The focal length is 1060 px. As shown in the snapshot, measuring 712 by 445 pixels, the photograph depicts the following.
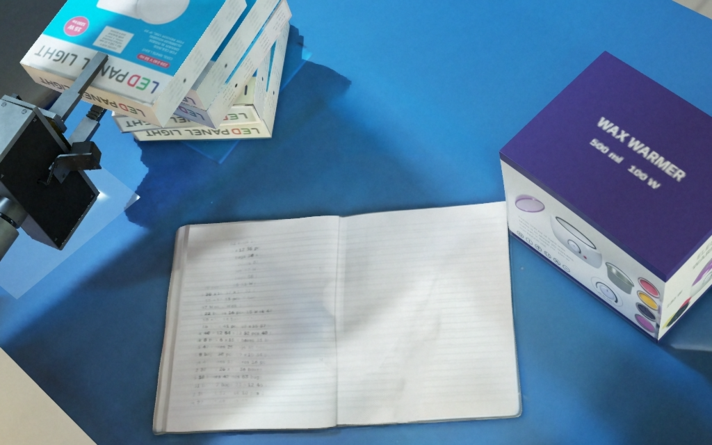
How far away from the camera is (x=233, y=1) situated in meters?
1.14

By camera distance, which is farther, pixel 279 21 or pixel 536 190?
pixel 279 21

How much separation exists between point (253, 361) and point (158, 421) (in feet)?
0.38

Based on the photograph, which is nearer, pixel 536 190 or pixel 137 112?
pixel 536 190

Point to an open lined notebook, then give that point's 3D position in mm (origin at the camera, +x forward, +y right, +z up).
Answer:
[351,334], at (1122, -5, -118)

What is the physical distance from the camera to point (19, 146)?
3.328ft

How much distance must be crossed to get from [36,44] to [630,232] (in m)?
0.66

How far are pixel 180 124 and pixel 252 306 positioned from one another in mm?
248

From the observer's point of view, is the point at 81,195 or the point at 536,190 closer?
the point at 536,190

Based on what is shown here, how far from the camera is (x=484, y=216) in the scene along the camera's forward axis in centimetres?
116.0

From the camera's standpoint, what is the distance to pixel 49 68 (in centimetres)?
112.7

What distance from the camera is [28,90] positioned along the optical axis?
4.498ft

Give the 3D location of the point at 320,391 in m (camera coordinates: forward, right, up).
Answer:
(1.094, -0.036, -0.175)

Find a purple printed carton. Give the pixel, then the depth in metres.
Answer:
(621, 173), 0.975 metres

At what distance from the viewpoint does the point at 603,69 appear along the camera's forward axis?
1037 mm

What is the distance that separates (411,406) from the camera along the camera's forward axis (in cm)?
106.8

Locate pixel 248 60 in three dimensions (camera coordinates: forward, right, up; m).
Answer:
(1.215, -0.123, 0.186)

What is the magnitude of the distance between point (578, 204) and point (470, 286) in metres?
0.19

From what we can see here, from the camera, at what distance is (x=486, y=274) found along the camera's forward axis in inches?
44.28
